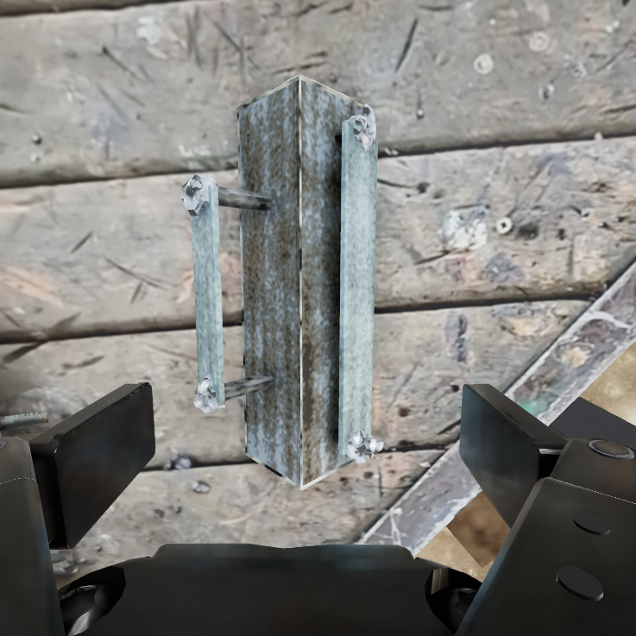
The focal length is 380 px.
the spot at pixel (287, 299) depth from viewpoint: 16.8 centimeters.
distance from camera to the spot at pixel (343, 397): 16.8 centimeters.
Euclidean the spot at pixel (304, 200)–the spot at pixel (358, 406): 9.6 centimeters.
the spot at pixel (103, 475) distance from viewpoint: 8.2 centimeters.
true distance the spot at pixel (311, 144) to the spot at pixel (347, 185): 2.3 centimeters.
